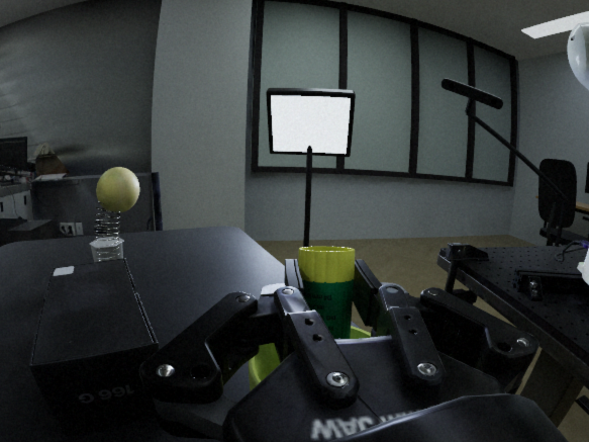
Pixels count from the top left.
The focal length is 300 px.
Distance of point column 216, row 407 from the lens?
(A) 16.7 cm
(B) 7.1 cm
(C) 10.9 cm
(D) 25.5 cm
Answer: (B) 7.1 cm
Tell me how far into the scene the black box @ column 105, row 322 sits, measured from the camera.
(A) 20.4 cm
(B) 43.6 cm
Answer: (A) 20.4 cm
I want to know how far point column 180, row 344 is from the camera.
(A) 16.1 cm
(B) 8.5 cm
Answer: (B) 8.5 cm
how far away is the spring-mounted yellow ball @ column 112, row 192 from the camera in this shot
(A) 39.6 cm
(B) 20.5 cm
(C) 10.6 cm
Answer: (A) 39.6 cm
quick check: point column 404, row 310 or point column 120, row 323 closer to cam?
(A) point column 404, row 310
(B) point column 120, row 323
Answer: (A) point column 404, row 310
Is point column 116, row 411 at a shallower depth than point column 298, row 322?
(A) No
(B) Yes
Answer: (A) No
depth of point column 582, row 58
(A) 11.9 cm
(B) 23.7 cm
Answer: (B) 23.7 cm
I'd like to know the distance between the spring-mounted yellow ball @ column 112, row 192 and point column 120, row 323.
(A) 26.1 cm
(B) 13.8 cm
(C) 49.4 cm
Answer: (A) 26.1 cm
